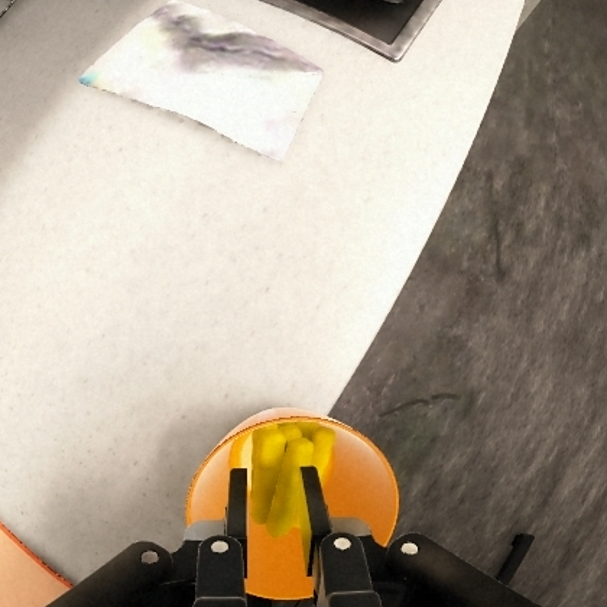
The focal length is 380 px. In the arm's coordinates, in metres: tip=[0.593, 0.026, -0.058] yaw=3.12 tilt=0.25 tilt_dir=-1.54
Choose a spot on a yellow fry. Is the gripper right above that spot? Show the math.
Yellow fry: pixel (282, 506)
Going straight down, the gripper lands at: (271, 468)
Error right in the picture ≈ 0.004 m
Error up in the picture ≈ -0.018 m
Picture right, in the arm's axes = (cos(yaw), sin(yaw)) = (cos(3.12), sin(3.12)) = (-1.000, 0.022)
Picture up, in the arm's axes = (-sin(yaw), cos(yaw)) = (-0.022, -1.000)
Move = error right × picture right + error up × picture up = 0.004 × (-1.000, 0.022) + (-0.018) × (-0.022, -1.000) = (-0.004, 0.018) m
Goal = tip + move = (0.593, 0.026) + (-0.004, 0.018) = (0.589, 0.044) m
Length of the move = √((-0.004)² + 0.018²) = 0.018 m
Lined up (within 0.02 m)? 0.018 < 0.02, so yes
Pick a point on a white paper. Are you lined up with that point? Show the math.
White paper: pixel (221, 68)
Going straight down, the gripper lands at: (271, 468)
Error right in the picture ≈ -0.030 m
Error up in the picture ≈ 0.225 m
Picture right, in the arm's axes = (cos(yaw), sin(yaw)) = (cos(3.12), sin(3.12)) = (-1.000, 0.022)
Picture up, in the arm's axes = (-sin(yaw), cos(yaw)) = (-0.022, -1.000)
Move = error right × picture right + error up × picture up = -0.030 × (-1.000, 0.022) + 0.225 × (-0.022, -1.000) = (0.025, -0.226) m
Goal = tip + move = (0.593, 0.026) + (0.025, -0.226) = (0.618, -0.200) m
Length of the move = √(0.025² + (-0.226)²) = 0.227 m
Lined up (within 0.02 m)? 0.227 ≥ 0.02, so no
